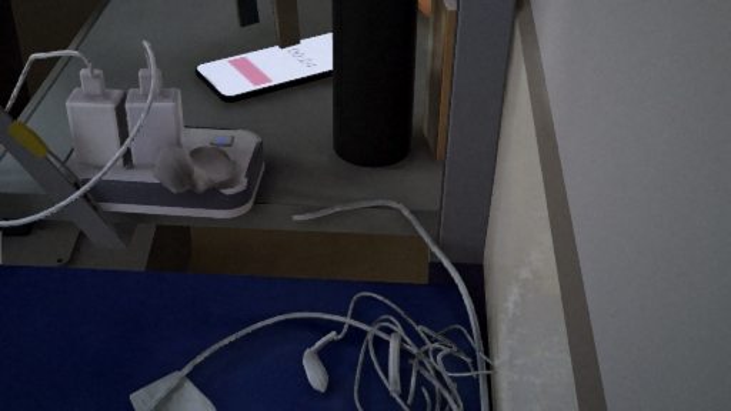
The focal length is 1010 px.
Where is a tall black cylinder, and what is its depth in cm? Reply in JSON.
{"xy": [381, 139], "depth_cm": 80.3}
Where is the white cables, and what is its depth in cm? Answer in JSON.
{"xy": [386, 203], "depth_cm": 77.2}
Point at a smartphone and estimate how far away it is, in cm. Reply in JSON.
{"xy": [311, 67], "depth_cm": 94.8}
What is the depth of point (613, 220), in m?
0.349
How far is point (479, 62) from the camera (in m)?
0.650
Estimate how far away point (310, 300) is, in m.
0.695
